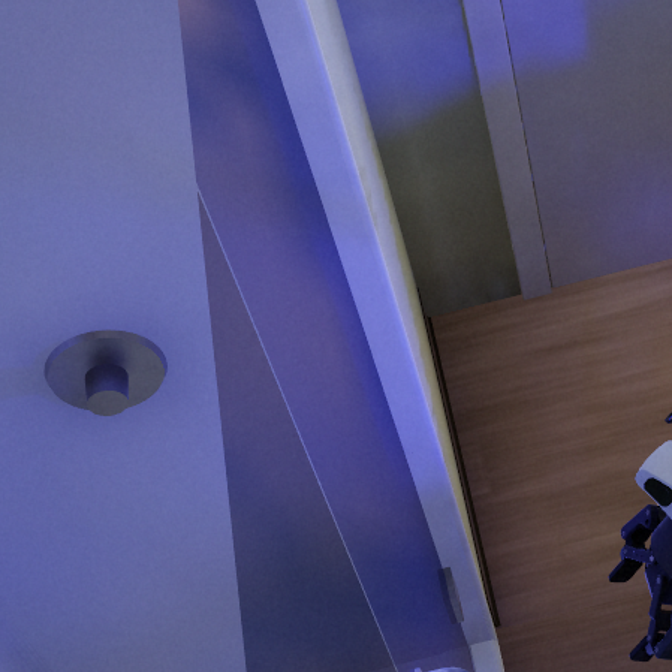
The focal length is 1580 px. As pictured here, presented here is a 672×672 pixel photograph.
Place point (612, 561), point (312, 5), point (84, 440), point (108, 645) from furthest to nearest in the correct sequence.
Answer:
point (612, 561) > point (108, 645) > point (84, 440) > point (312, 5)

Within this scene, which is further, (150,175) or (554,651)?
(554,651)

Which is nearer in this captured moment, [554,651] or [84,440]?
[84,440]

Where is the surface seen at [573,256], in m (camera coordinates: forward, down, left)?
(3.422, -0.173, -0.520)

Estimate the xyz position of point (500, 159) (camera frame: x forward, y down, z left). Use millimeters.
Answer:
(3160, -356, -332)

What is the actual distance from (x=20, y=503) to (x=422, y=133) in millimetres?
1139

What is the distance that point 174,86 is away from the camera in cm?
186.4

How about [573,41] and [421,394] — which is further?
[573,41]

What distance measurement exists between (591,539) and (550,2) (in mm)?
1044

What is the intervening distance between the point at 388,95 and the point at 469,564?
2.995 feet

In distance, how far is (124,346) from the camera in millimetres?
2186

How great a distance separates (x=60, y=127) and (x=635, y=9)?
4.621ft

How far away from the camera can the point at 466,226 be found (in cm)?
332.5

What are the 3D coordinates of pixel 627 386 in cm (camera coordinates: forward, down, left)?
(329.3, 10.7, -61.4)

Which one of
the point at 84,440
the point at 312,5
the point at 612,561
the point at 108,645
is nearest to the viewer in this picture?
the point at 312,5

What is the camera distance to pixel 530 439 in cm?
326.6

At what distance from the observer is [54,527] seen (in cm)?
250.4

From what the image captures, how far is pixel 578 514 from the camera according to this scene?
3130 mm

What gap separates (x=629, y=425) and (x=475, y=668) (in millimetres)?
630

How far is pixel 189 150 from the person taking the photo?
1.944m

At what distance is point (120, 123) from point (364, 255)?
401mm

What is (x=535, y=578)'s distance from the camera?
3062mm

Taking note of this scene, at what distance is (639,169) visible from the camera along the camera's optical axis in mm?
3245
